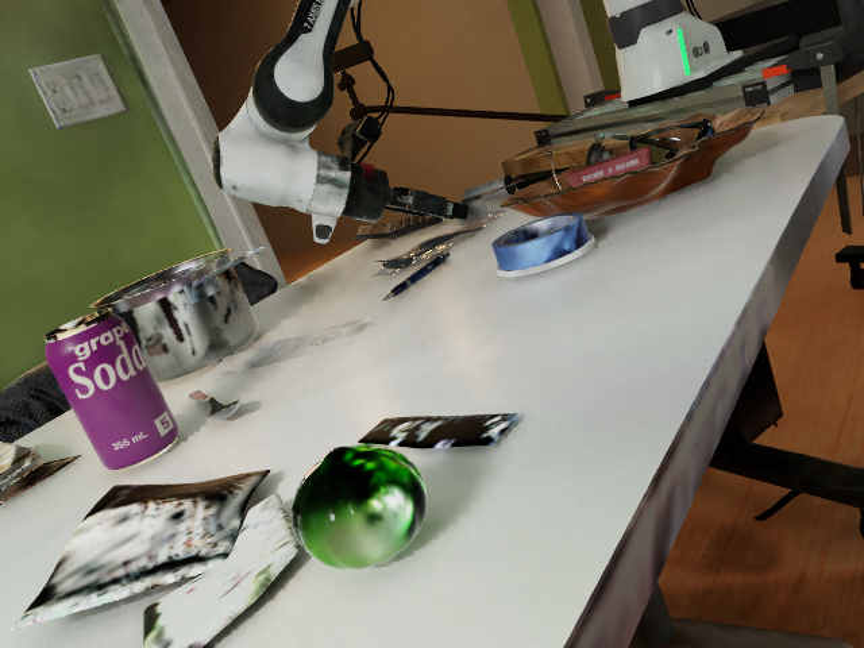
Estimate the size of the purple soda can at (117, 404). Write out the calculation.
Real size ≈ 13.4 cm
Edge pixels: (75, 320), (147, 462)
Size in the image = √((147 − 75)² + (462 − 320)²) = 159 px
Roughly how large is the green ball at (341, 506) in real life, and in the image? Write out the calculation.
Real size ≈ 6.2 cm
Edge pixels: (291, 506), (426, 506)
Size in the image = 426 − 291 = 135 px
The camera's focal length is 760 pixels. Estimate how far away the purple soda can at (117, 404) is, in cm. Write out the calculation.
Depth = focal length × real size / size in the image = 760 × 13.4 / 159 = 64.1 cm
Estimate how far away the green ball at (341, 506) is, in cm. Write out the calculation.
Depth = focal length × real size / size in the image = 760 × 6.2 / 135 = 34.9 cm
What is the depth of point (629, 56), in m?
1.27
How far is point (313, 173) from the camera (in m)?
1.01
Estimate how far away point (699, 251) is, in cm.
62.0
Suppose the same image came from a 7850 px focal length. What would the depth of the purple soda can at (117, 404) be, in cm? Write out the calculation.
Depth = focal length × real size / size in the image = 7850 × 13.4 / 159 = 661.6 cm
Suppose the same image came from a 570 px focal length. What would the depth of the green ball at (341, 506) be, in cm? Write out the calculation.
Depth = focal length × real size / size in the image = 570 × 6.2 / 135 = 26.2 cm
